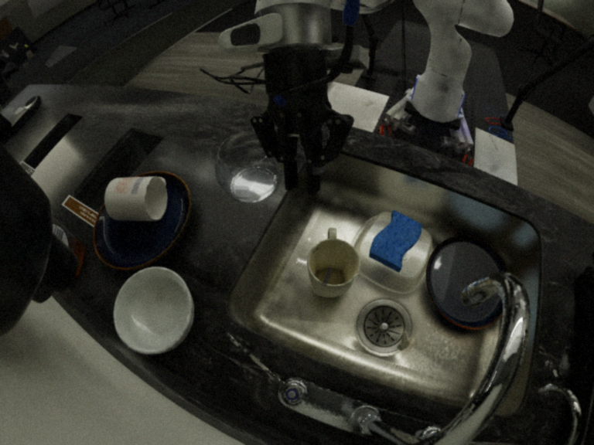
(1) What's the distance from my viewpoint to the white bowl at column 148, row 309?
Solution: approximately 42.0 cm
(2) Which of these two is further from the camera: the white mug at column 121, row 194, the point at column 133, row 436?
Solution: the white mug at column 121, row 194
(3) How far into the scene is the faucet handle at column 292, row 393, counting from the camera?
Solution: approximately 30.0 cm
(4) Is the blue sponge at column 390, row 246 nearer the camera than the spout at column 468, row 419, or is it the reverse?
Solution: the spout
(5) Is the cream mug at column 329, row 252 less than 110 cm out from the lens? Return a boolean.
Solution: true
